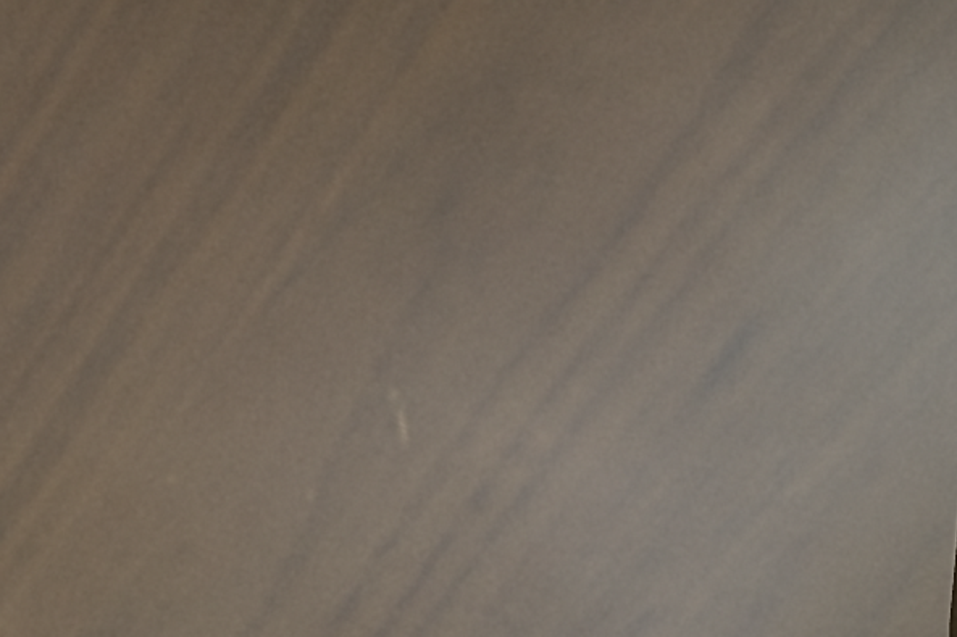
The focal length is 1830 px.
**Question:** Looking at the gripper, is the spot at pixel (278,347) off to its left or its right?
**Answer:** Left.

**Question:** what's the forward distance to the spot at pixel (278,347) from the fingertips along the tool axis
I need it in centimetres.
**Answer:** About 11.8 centimetres.

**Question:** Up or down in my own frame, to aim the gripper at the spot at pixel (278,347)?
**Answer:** Down.

